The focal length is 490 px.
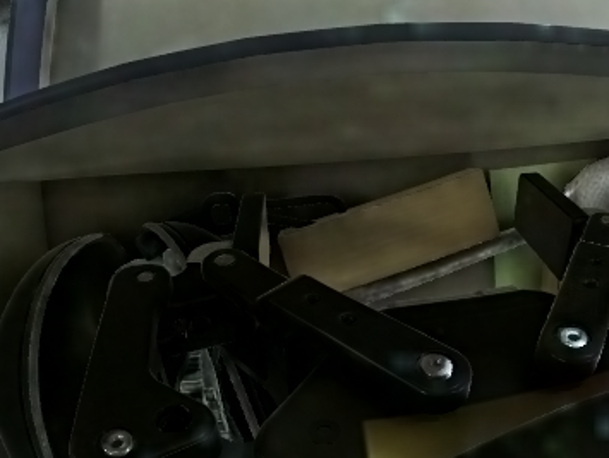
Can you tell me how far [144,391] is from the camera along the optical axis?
7.7cm

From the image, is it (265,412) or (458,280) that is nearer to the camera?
(265,412)

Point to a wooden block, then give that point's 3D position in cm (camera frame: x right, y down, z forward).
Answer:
(343,241), at (1.3, 0.4, 16.6)

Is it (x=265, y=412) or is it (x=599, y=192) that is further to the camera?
(x=599, y=192)

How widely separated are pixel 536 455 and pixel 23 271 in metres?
0.181

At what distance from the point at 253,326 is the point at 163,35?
118 mm

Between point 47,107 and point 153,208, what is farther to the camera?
point 153,208

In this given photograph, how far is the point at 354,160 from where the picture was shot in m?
0.177

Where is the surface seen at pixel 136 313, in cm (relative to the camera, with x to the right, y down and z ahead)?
(-3.4, 1.8, 9.6)

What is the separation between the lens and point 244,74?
0.071 meters

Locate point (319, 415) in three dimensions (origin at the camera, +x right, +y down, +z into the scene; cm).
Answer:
(0.2, 3.0, 7.5)

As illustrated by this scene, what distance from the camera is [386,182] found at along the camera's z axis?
17.8 cm

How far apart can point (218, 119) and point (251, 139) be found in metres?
0.034

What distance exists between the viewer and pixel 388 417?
7.4 cm

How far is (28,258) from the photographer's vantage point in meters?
0.171

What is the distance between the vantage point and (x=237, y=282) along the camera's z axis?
4.13 inches

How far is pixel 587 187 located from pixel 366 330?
13.9 cm

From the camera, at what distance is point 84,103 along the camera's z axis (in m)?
0.068
